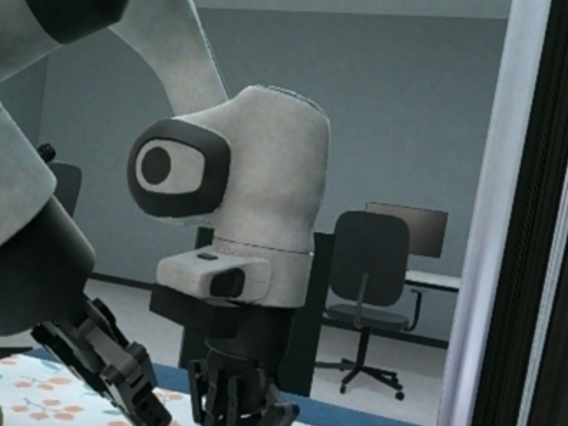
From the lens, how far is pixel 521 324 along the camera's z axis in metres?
0.89

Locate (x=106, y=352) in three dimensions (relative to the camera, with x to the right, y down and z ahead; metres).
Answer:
(-0.093, 0.073, 0.301)

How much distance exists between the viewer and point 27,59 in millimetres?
330

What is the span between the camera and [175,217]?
1.687 feet

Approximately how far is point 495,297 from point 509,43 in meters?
0.50

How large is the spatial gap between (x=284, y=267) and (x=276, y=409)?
0.373ft

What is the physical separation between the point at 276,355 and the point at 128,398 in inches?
7.75

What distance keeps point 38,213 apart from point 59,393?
0.50 metres

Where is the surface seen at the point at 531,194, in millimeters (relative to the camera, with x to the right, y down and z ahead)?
(390, -27, 1013)

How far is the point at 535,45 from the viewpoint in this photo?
4.041 ft

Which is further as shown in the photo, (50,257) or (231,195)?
(231,195)

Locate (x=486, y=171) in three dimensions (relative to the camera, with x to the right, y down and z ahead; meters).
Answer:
(0.401, -0.080, 1.264)

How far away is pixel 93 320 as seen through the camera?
0.998ft

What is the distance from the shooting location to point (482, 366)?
1204 mm

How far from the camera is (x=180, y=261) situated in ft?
1.55

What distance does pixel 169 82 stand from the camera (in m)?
0.64

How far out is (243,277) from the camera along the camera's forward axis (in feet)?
1.53

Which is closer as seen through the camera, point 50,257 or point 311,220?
point 50,257

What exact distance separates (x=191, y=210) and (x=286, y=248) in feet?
0.28

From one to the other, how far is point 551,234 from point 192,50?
50.1cm
